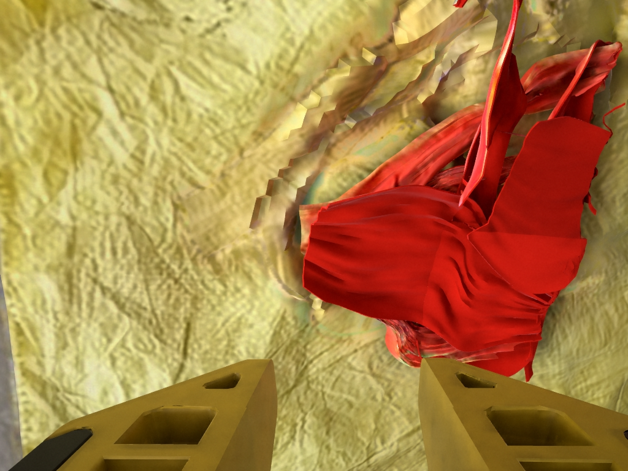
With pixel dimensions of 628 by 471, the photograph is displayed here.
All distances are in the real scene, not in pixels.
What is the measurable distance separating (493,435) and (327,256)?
0.129 metres

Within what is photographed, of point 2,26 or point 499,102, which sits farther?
point 499,102

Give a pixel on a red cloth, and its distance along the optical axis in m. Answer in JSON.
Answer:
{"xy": [493, 321], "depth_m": 0.226}

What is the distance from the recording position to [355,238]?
0.193 m

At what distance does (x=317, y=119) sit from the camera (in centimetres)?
18.0

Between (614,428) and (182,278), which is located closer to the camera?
(614,428)

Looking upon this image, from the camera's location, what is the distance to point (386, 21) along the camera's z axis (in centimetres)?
18.2

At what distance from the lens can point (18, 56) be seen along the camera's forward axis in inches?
5.92

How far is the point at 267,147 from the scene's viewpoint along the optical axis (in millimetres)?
181

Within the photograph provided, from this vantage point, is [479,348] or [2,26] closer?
[2,26]

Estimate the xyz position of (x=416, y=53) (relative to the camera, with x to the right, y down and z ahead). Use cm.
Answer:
(4.2, -7.5, 19.6)

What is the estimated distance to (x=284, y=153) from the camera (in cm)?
18.4

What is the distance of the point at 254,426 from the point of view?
0.077 meters

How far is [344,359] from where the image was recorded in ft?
0.768

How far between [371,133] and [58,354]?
0.162m

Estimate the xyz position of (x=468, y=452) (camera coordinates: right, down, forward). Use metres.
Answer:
(0.020, 0.028, 0.062)

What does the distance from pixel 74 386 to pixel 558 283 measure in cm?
21.6

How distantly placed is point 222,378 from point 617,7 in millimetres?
227
